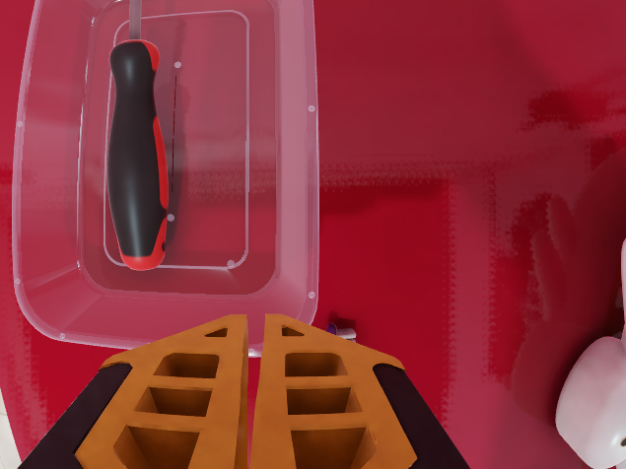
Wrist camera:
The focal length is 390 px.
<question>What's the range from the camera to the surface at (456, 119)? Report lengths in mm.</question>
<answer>172 mm from the camera.</answer>
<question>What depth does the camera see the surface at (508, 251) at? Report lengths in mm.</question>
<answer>The surface at (508, 251) sits about 178 mm away.</answer>
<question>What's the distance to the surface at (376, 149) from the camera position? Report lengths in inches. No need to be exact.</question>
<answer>Depth: 7 in.</answer>
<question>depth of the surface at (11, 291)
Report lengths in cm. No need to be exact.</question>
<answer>It's 16 cm away.</answer>
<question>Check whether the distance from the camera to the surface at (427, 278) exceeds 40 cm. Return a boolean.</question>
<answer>False</answer>
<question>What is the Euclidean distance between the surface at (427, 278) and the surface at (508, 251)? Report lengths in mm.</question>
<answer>Somewhere around 46 mm.</answer>
